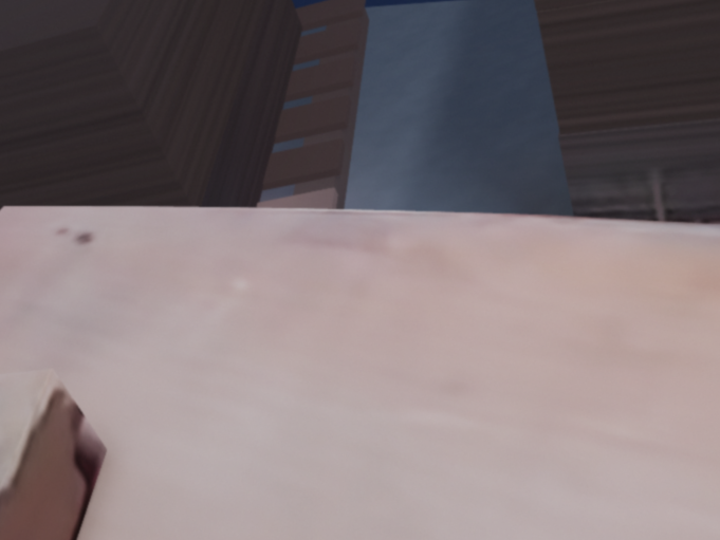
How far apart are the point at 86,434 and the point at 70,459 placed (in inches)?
0.64

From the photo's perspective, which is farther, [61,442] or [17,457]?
[61,442]

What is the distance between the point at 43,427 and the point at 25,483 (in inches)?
0.94

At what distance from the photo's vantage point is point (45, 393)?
0.349m

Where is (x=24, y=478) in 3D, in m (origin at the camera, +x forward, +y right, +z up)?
(0.330, -0.128, -0.079)

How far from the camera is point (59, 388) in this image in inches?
14.15

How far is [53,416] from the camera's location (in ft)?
1.157

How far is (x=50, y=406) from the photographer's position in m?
0.351

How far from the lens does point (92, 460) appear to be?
1.246ft

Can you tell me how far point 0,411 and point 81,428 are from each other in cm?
3.9

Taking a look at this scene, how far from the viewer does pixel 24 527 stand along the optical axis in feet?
1.074

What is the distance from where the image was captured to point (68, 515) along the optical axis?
0.357 metres

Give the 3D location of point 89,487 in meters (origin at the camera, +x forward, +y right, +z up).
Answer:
(0.375, -0.117, -0.094)

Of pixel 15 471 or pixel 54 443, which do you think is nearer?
pixel 15 471

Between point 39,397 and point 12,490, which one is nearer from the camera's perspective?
point 12,490

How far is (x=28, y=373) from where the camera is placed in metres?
0.357

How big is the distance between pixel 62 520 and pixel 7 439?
0.147 feet

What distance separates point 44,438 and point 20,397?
1.9 centimetres

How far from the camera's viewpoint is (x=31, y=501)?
1.092ft

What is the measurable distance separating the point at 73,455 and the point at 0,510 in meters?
0.053

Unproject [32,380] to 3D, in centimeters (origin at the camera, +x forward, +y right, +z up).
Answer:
(35.2, -13.3, -4.5)
